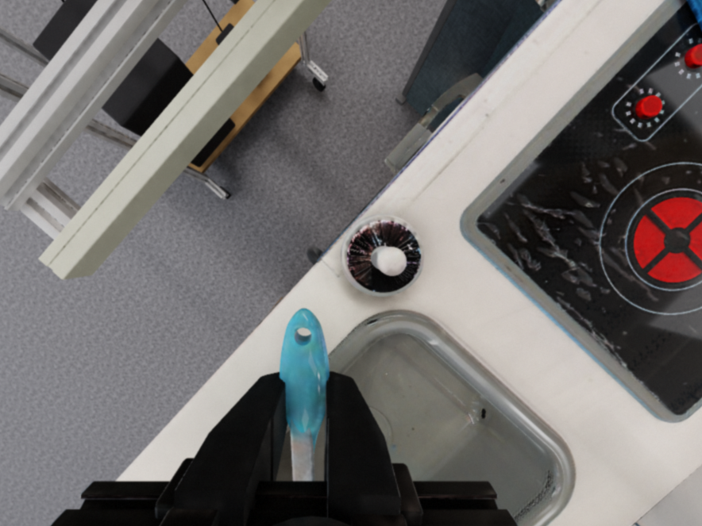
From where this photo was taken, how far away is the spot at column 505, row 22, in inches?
The depth is 16.8 inches.
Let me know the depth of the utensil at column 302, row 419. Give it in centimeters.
I'd say 9.3 centimeters.
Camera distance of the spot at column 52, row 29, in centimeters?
35.6 centimeters or so.
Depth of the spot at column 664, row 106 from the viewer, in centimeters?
That's 15.7 centimeters.
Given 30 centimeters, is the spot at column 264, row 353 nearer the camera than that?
yes
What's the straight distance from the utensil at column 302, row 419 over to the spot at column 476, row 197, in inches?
~6.0 inches
